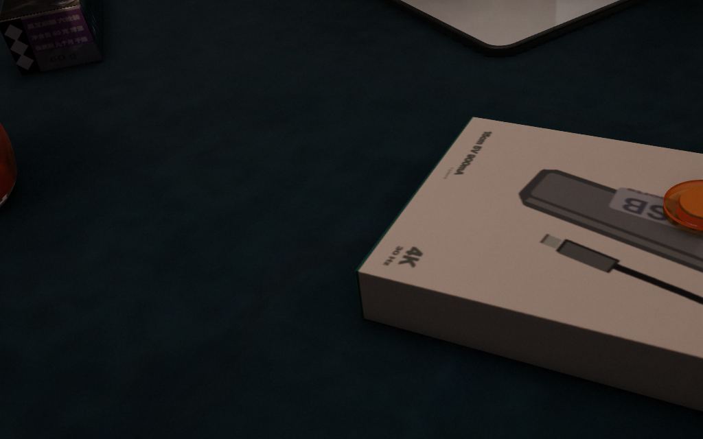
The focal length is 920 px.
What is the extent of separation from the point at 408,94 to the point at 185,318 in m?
0.182

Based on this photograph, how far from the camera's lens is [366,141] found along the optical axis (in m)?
0.435

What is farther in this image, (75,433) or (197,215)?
(197,215)

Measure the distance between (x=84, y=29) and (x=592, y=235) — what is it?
1.079 ft

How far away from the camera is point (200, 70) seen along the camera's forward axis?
1.688ft

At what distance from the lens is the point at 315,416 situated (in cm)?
30.0

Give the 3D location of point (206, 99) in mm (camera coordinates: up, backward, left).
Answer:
(63, -486, 76)

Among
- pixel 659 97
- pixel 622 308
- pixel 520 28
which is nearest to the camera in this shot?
pixel 622 308

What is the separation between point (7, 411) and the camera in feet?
1.039

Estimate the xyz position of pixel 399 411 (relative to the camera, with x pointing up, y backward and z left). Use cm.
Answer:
(-6.2, -29.8, -1.6)

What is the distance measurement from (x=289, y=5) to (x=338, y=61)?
3.50 inches

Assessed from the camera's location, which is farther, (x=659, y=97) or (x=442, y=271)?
(x=659, y=97)

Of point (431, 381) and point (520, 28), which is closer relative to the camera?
point (431, 381)

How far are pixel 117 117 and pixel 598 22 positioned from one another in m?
0.266

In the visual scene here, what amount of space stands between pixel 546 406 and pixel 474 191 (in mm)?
93

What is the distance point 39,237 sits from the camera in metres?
0.399

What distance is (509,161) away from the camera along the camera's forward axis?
0.367 metres

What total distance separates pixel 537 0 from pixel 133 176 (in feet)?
0.830

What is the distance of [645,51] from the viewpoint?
477 millimetres

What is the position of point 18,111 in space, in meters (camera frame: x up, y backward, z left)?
(0.058, -0.498, 0.179)

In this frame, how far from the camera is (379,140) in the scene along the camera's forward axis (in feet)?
1.425

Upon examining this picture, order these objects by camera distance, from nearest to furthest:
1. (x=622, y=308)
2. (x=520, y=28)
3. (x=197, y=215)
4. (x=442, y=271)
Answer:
(x=622, y=308)
(x=442, y=271)
(x=197, y=215)
(x=520, y=28)

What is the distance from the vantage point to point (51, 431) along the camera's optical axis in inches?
12.09
